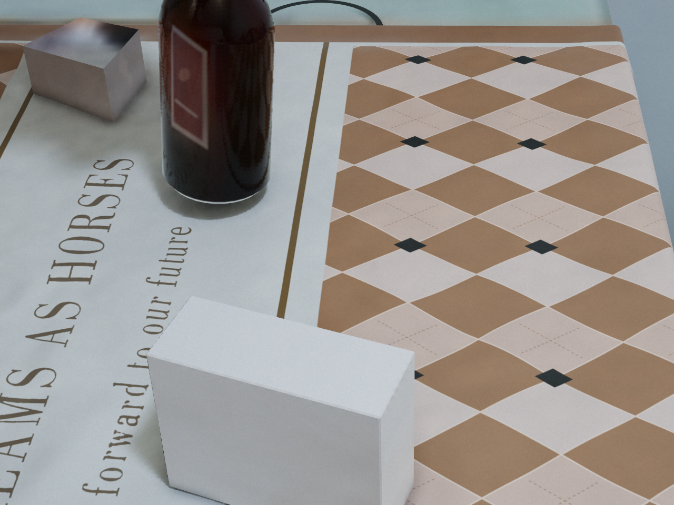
Question: From where this photo was taken, how far away is the tall white box at pixel (222, 416), in metres?
Answer: 0.592 m

Question: From where this photo was taken, how far away is point (103, 98), in metres?
Answer: 0.923 m

Question: From where this photo was taken, how far away is the dark bottle at pixel (222, 97), in metres?
Answer: 0.767 m

Question: From where this photo was taken, how far away is the small box at pixel (75, 54), in metres?
Answer: 0.926 m

Question: From where this photo was taken, how far away is point (358, 365), in metres?
Answer: 0.575 m

